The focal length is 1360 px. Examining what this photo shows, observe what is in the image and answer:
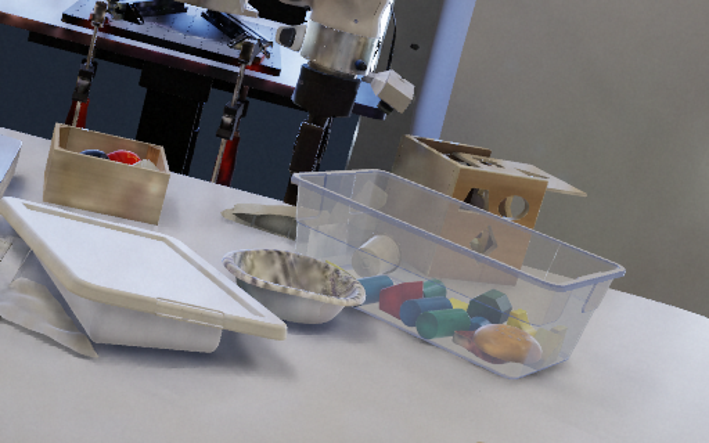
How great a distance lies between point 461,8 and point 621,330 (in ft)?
4.697

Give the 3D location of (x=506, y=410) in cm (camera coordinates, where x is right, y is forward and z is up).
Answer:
(14.2, 127.8, -17.7)

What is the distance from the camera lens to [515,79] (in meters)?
2.857

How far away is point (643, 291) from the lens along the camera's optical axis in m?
3.012

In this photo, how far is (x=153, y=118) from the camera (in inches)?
75.46

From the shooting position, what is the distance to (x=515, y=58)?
284.5 centimetres

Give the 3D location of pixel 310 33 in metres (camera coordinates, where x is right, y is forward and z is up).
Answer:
(-0.051, 1.606, 0.221)

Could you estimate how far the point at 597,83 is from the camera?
286.8cm

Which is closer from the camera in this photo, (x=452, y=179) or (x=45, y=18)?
(x=452, y=179)

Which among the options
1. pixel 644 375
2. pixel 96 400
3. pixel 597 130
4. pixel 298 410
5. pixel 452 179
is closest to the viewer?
pixel 96 400

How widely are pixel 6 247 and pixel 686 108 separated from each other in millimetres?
1898

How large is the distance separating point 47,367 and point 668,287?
84.47 inches

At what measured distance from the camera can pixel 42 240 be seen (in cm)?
122.5

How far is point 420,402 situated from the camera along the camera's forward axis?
1.236 metres

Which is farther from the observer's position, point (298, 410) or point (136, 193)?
point (136, 193)

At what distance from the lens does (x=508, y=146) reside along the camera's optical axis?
2.895 m

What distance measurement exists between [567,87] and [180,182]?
1299mm
